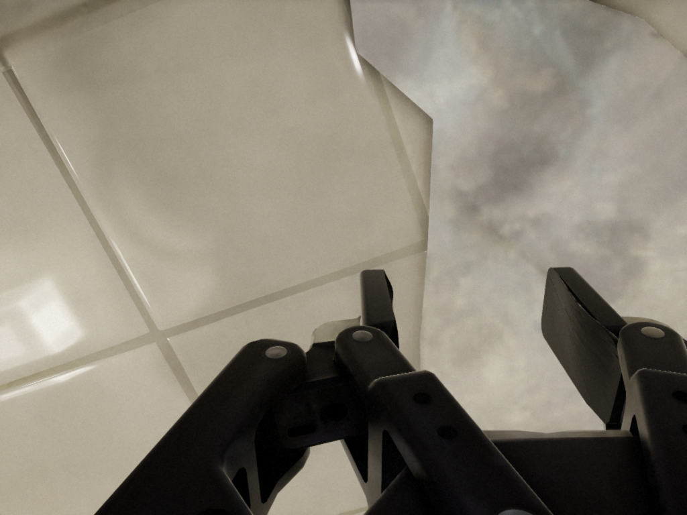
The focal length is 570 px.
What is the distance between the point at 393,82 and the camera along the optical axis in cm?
17.9

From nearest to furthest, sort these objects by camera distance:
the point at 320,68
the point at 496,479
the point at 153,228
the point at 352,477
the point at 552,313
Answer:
the point at 496,479, the point at 552,313, the point at 320,68, the point at 153,228, the point at 352,477

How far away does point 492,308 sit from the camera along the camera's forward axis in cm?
21.1

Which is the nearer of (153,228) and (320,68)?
(320,68)

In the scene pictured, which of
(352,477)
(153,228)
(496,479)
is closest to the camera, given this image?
(496,479)

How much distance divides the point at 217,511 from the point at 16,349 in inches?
7.30

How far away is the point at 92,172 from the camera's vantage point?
7.82 inches

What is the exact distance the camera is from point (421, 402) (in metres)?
0.093

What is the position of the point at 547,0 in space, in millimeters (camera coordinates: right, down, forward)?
(61, -77, 171)

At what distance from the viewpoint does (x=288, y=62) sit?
0.604ft

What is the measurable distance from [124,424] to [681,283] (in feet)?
0.730

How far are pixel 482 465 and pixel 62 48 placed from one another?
179mm

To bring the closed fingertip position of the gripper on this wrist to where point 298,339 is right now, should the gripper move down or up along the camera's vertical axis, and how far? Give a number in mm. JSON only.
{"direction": "down", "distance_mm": 21}

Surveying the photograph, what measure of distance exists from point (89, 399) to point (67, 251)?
66 mm

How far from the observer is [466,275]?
0.678 ft

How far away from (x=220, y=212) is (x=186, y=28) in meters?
0.061

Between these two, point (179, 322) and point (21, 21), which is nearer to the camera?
point (21, 21)

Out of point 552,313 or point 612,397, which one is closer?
point 612,397

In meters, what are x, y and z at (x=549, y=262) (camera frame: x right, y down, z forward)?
(0.073, 0.002, 0.202)

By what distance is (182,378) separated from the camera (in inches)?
9.09

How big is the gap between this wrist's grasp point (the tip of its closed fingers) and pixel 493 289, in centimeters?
4.2

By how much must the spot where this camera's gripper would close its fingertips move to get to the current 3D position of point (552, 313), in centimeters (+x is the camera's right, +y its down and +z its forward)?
(2.3, 0.5, -1.0)

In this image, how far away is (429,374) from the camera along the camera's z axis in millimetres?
101

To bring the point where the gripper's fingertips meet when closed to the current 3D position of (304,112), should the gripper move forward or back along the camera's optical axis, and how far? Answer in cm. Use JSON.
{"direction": "forward", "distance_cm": 2.0}

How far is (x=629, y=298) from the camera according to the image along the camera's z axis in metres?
0.202

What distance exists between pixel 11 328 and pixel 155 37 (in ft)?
0.416

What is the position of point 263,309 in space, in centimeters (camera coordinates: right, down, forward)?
(-3.0, 2.0, 21.8)
